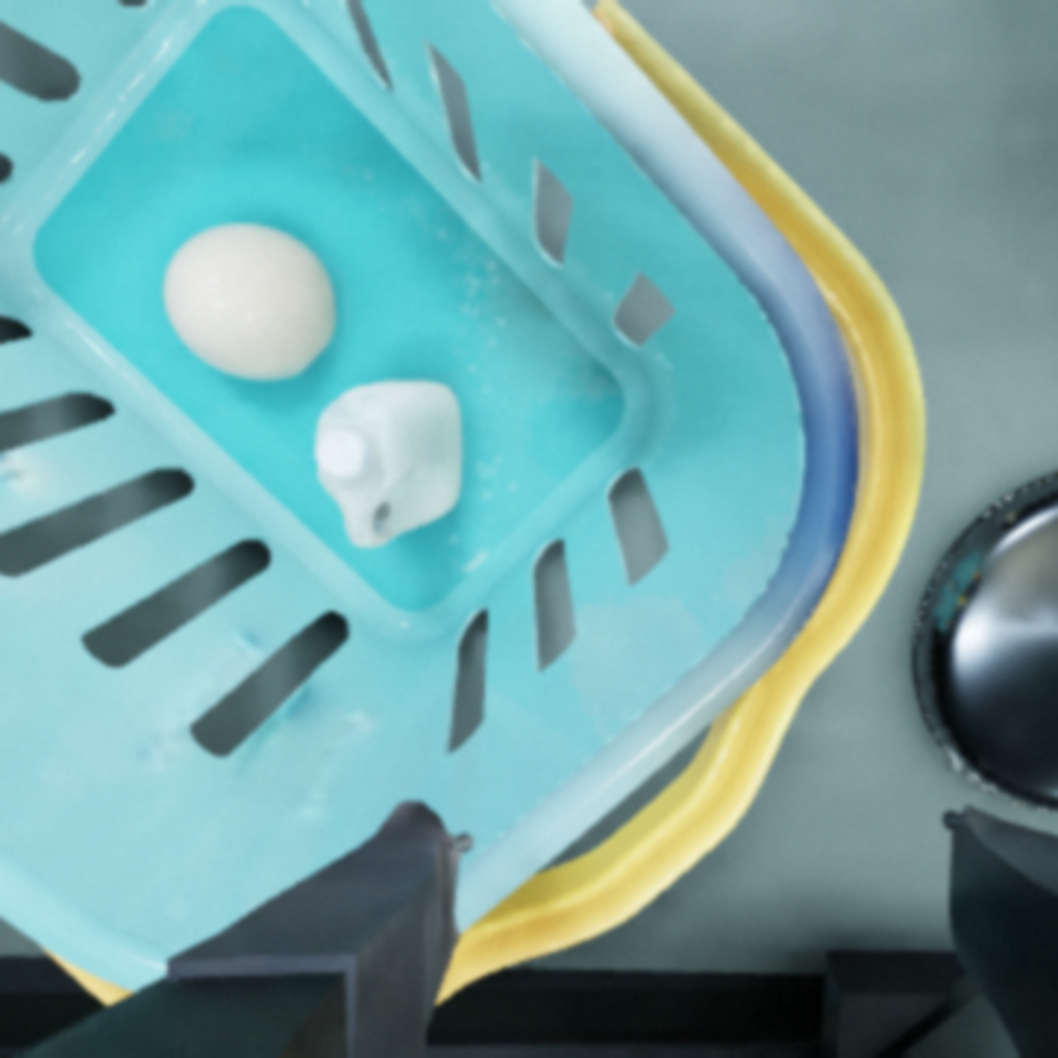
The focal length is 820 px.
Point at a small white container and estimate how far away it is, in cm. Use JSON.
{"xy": [380, 456], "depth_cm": 19.4}
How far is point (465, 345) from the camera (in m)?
0.248
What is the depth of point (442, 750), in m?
0.197
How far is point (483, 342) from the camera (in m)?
0.247
